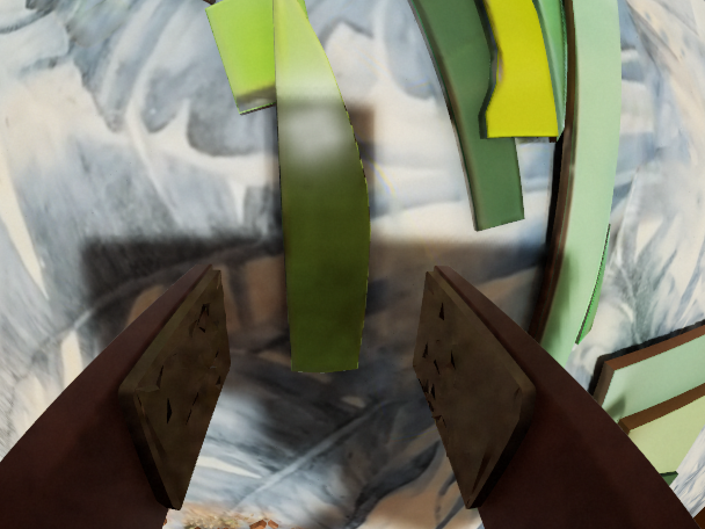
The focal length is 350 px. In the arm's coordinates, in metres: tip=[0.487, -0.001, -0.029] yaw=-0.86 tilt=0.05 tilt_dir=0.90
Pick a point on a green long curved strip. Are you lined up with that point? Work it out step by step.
Green long curved strip: at (319, 314)
Where the gripper would land: (322, 283)
Gap right in the picture ≈ 0.000 m
Gap up in the picture ≈ -0.009 m
Picture right, in the arm's axes = (cos(yaw), sin(yaw)) = (cos(-0.86), sin(-0.86)) = (0.652, -0.758)
Picture up, in the arm's axes = (-sin(yaw), cos(yaw)) = (0.758, 0.652)
Move = gap right × picture right + gap up × picture up = 0.000 × (0.652, -0.758) + (-0.009) × (0.758, 0.652) = (-0.007, -0.006) m
New position = tip + move = (0.487, -0.001) + (-0.007, -0.006) = (0.480, -0.007) m
Distance to move = √((-0.007)² + (-0.006)²) = 0.009 m
Lined up (within 0.02 m)? 0.009 < 0.02, so yes
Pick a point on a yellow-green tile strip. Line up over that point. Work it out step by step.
Yellow-green tile strip: at (509, 6)
Where the gripper would land: (322, 283)
Gap right in the picture ≈ 0.051 m
Gap up in the picture ≈ 0.083 m
Picture right, in the arm's axes = (cos(yaw), sin(yaw)) = (cos(-0.86), sin(-0.86)) = (0.652, -0.758)
Picture up, in the arm's axes = (-sin(yaw), cos(yaw)) = (0.758, 0.652)
Move = gap right × picture right + gap up × picture up = 0.051 × (0.652, -0.758) + 0.083 × (0.758, 0.652) = (0.096, 0.015) m
New position = tip + move = (0.487, -0.001) + (0.096, 0.015) = (0.583, 0.014) m
Distance to move = √(0.096² + 0.015²) = 0.097 m
Lined up already (within 0.02 m)? 0.097 ≥ 0.02, so no
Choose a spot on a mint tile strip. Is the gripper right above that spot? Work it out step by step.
Mint tile strip: at (559, 284)
Where the gripper would land: (322, 283)
Gap right in the picture ≈ 0.074 m
Gap up in the picture ≈ 0.002 m
Picture right, in the arm's axes = (cos(yaw), sin(yaw)) = (cos(-0.86), sin(-0.86)) = (0.652, -0.758)
Picture up, in the arm's axes = (-sin(yaw), cos(yaw)) = (0.758, 0.652)
Move = gap right × picture right + gap up × picture up = 0.074 × (0.652, -0.758) + 0.002 × (0.758, 0.652) = (0.050, -0.055) m
New position = tip + move = (0.487, -0.001) + (0.050, -0.055) = (0.537, -0.056) m
Distance to move = √(0.050² + (-0.055)²) = 0.074 m
Lined up (within 0.02 m)? 0.074 ≥ 0.02, so no
